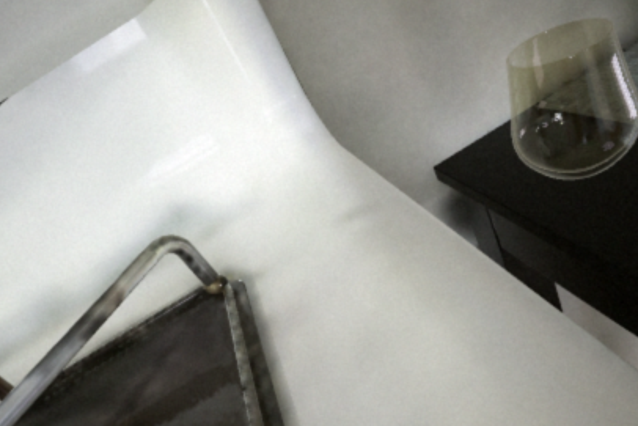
Question: From the camera, how far is the clear drinking glass located at (x=575, y=132), in millimetres? Just the number.
Answer: 344

Question: How long is it, the clear drinking glass located at (x=575, y=132), in millimetres? Just the number.
Answer: 121

